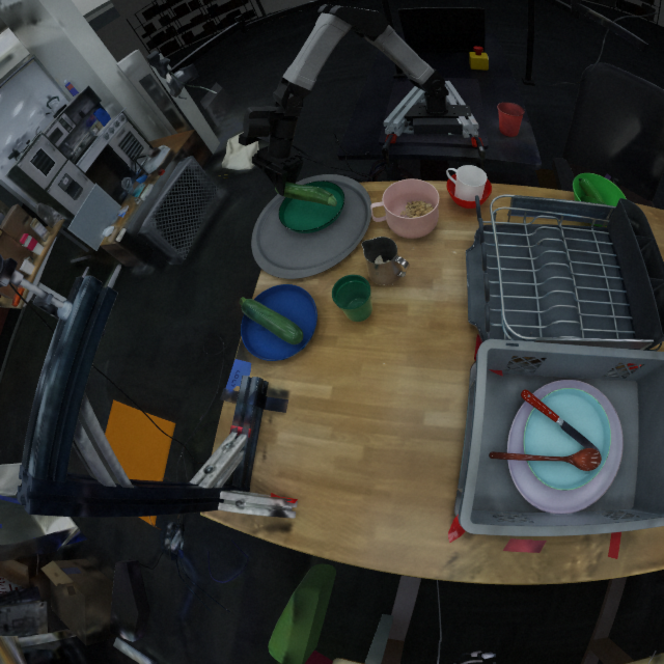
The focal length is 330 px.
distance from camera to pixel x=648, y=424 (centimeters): 39.6
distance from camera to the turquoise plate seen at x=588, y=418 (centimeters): 47.1
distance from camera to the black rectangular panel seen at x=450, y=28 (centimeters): 89.1
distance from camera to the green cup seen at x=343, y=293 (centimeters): 67.4
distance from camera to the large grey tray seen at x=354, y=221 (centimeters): 79.2
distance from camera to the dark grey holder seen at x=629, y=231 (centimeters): 44.0
